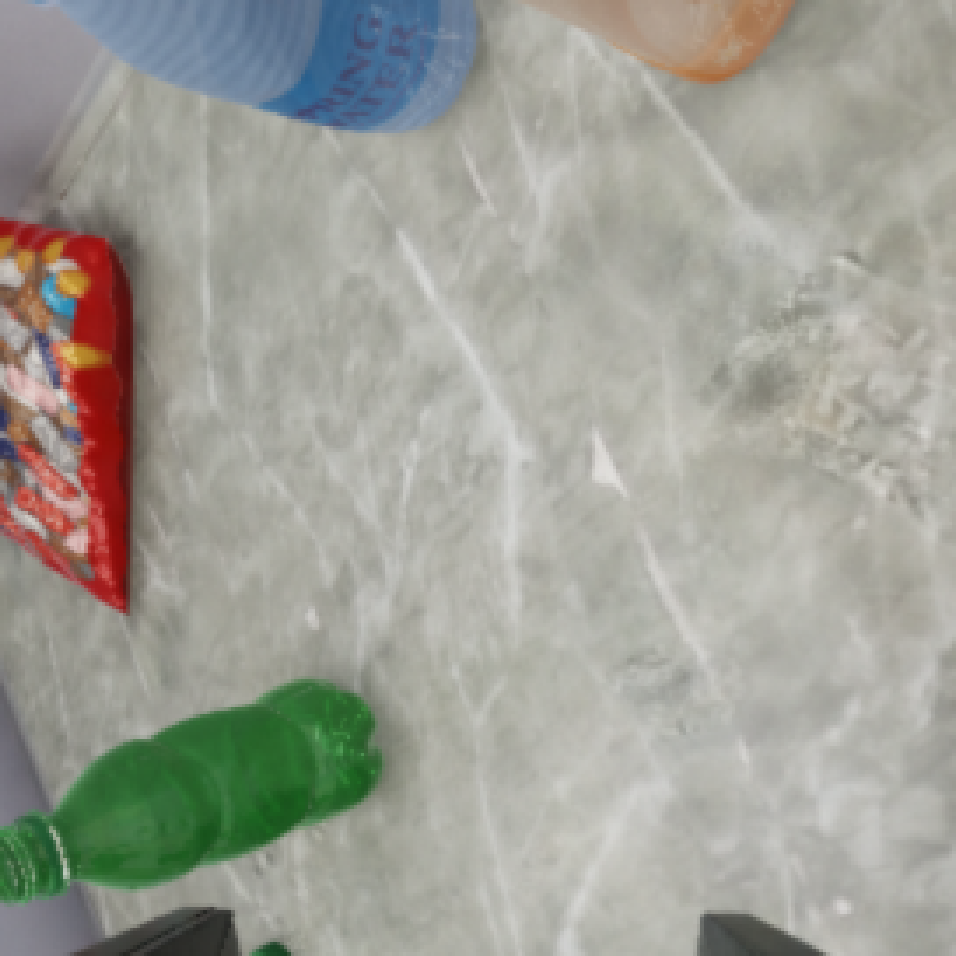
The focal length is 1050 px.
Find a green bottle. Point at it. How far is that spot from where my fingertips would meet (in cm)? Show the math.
Where the fingertips would meet: pixel (464, 895), depth: about 10.9 cm
Green bottle: pixel (190, 817), depth: about 38.2 cm
Ahead = object depth - fingertip depth = 38.2 - 10.9 = 27.3 cm
Right of the fingertips: about -11.3 cm
Down from the fingertips: about 4.4 cm
Straight-line distance = sqrt(ahead^2 + right^2 + down^2) = sqrt(27.3^2 + (-11.3)^2 + 4.4^2) = 29.9 cm
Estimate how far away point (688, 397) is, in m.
0.331
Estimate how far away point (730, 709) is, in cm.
34.4
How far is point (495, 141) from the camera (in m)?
0.358
